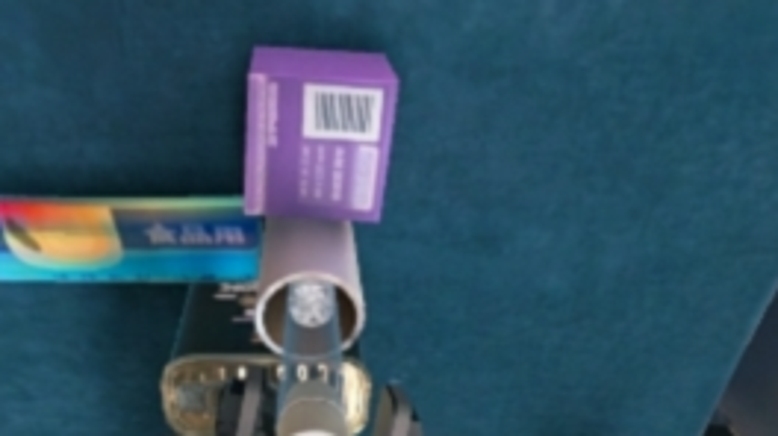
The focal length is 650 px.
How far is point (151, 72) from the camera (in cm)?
31.1
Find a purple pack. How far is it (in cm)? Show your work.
Position in the image: (325, 95)
Edge pixels: (315, 217), (324, 50)
Size in the image = sqrt((324 - 315)^2 + (217 - 50)^2) = 167 px
Physical size: about 7.7 cm
Depth = focal length * physical size / size in the image = 650 * 7.7 / 167 = 30.0 cm
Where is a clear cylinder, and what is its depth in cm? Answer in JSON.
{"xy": [302, 381], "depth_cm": 18.5}
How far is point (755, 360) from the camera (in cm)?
59.7
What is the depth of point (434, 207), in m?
0.356
